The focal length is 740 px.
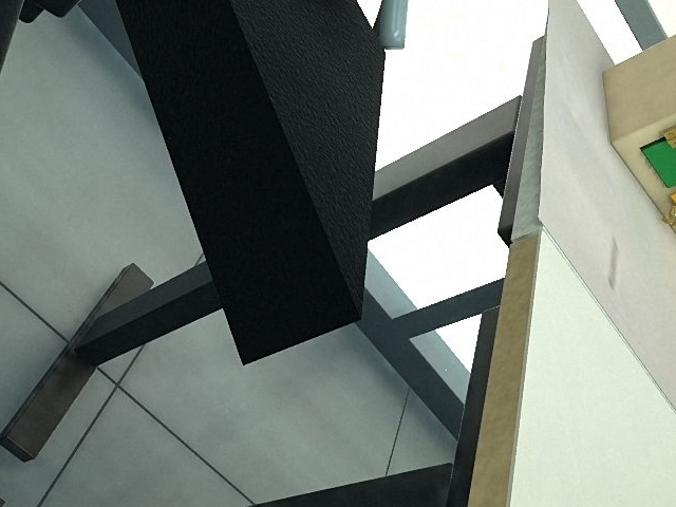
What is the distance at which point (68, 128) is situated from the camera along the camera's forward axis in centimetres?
122.8

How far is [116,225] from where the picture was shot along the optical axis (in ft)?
4.05

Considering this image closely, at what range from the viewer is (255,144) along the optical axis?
423 millimetres

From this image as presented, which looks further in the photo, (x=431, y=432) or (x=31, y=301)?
(x=431, y=432)

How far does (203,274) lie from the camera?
36.31 inches

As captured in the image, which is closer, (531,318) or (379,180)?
(531,318)

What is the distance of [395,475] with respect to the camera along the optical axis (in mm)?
414

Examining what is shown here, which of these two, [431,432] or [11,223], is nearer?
[11,223]

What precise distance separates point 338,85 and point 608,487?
29.5 centimetres

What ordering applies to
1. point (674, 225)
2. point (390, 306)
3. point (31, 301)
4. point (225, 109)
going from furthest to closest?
point (390, 306)
point (31, 301)
point (674, 225)
point (225, 109)

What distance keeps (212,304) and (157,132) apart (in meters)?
0.59

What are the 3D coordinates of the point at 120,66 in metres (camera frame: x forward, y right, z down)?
(1.370, -0.402, -0.348)

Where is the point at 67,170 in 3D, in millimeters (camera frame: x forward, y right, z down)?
(1197, -439, -134)

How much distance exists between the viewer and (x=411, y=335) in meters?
1.60

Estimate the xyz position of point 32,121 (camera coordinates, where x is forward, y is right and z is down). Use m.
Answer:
(1.179, -0.488, -0.210)

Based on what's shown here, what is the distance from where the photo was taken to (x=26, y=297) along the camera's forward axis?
3.500ft

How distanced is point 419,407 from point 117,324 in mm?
899

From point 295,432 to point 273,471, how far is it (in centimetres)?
9.7

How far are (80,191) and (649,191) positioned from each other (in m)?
0.87

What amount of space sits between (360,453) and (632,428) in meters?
1.08

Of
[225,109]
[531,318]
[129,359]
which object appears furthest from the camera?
[129,359]

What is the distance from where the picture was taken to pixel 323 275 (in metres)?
0.39

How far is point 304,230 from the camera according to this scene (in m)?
0.40
